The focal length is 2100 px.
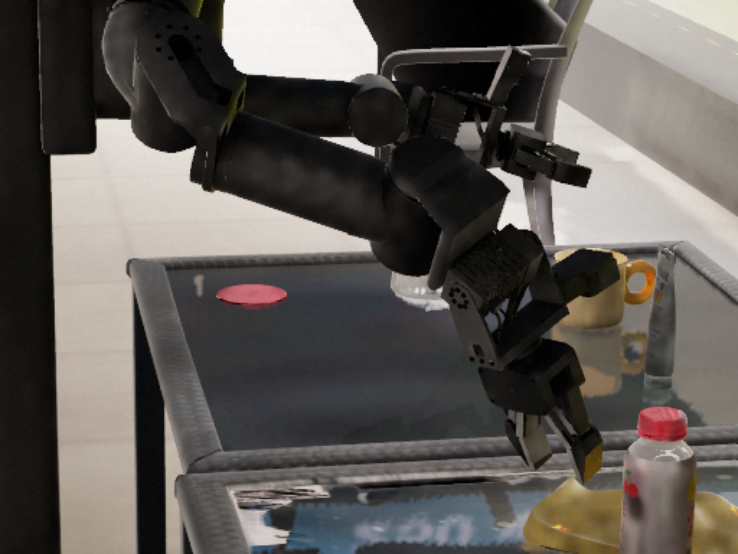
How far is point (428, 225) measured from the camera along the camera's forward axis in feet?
6.10

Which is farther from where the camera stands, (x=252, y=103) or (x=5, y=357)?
(x=252, y=103)

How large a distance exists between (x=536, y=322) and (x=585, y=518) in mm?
221

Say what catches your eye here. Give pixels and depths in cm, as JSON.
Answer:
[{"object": "plastic drink bottle", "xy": [660, 507], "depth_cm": 177.4}, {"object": "round red coaster", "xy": [260, 297], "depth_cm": 276.1}]

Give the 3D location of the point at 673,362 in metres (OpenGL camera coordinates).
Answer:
(0.352, -0.099, -2.426)

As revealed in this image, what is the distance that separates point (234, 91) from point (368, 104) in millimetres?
818

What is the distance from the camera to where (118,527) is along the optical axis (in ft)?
12.63

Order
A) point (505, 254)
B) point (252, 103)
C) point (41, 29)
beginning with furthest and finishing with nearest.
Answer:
point (252, 103) → point (41, 29) → point (505, 254)

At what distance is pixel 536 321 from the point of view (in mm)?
1910

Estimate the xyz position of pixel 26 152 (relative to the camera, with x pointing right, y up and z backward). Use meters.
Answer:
(-0.379, 0.138, -2.322)

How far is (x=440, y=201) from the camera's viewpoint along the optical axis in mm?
1834

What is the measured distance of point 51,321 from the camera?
2383 millimetres

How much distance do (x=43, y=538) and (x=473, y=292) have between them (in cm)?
81.9

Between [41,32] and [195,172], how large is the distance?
18.01 inches

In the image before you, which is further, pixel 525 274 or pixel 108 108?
pixel 108 108

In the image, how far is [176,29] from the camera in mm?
1896

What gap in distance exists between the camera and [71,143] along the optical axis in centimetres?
230.8

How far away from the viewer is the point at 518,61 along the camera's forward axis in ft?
8.86
